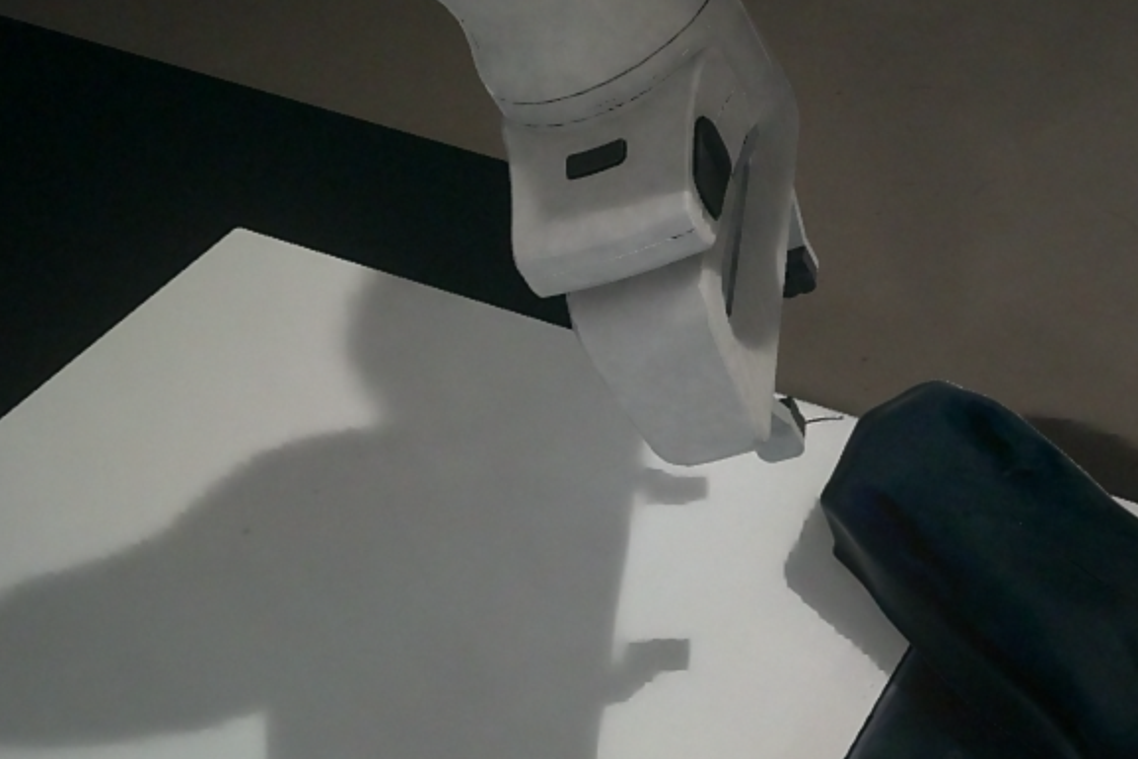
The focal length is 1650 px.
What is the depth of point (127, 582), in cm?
74.4
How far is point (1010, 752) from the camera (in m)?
0.633
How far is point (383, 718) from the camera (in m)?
0.673
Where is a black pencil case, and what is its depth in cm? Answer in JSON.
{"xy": [1016, 554], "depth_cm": 63.5}
